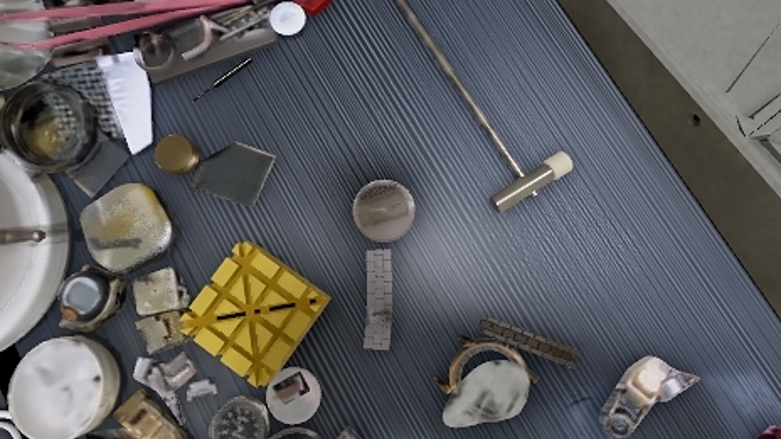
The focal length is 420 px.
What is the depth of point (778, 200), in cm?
24.1
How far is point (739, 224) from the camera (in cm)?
27.6
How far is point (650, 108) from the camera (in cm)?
27.9
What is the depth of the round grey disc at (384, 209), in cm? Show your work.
True span ≈ 3.1 cm
Endpoints: (362, 232), (405, 189)
Apparent span = √((405 - 362)² + (232 - 189)²) = 61 px
Distance = focal length · true span / apparent span = 420 · 3.1 / 61 = 21.3 cm
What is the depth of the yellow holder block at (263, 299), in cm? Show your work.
True span ≈ 5.1 cm
Endpoints: (222, 355), (288, 267)
Apparent span = √((288 - 222)² + (355 - 267)²) = 110 px
Distance = focal length · true span / apparent span = 420 · 5.1 / 110 = 19.5 cm
